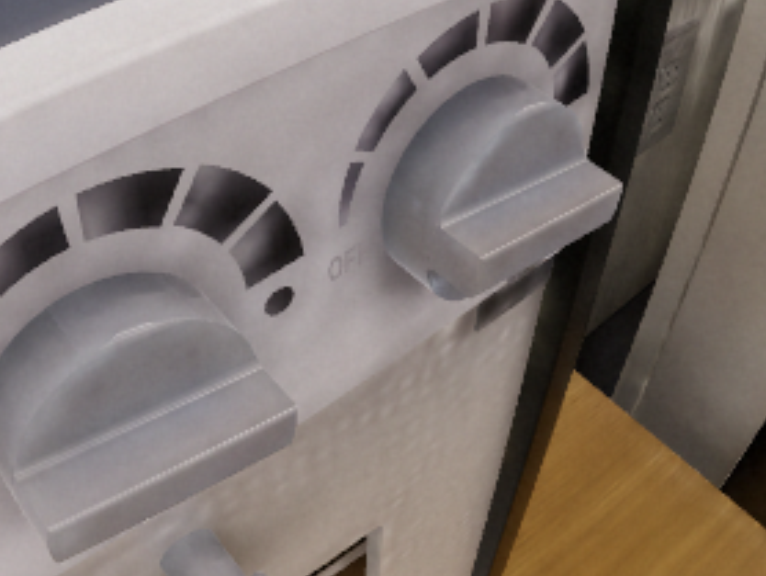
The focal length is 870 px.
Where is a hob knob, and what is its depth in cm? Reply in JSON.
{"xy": [467, 232], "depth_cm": 13.2}
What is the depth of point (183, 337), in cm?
10.8
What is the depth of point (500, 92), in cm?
13.7
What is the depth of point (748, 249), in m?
0.607
